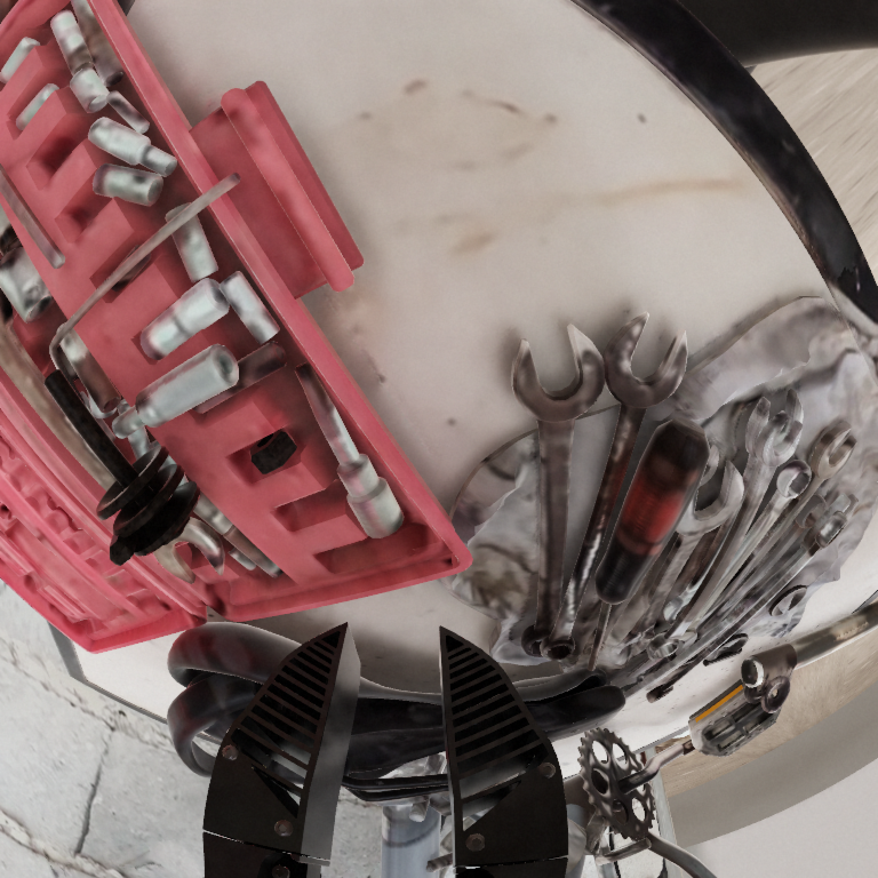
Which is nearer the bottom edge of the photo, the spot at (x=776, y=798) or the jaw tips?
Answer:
The spot at (x=776, y=798).
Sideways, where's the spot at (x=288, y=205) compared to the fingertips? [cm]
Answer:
2 cm to the left.
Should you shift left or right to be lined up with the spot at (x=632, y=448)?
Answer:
Right.
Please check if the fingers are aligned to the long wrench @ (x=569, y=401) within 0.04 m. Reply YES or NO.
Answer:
NO.
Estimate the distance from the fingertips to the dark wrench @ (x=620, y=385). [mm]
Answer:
Approx. 101 mm.
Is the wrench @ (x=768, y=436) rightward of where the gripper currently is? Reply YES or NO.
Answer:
YES.
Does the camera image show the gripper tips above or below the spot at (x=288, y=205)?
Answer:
Below.
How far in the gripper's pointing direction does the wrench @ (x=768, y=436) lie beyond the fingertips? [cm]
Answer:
Approx. 4 cm.
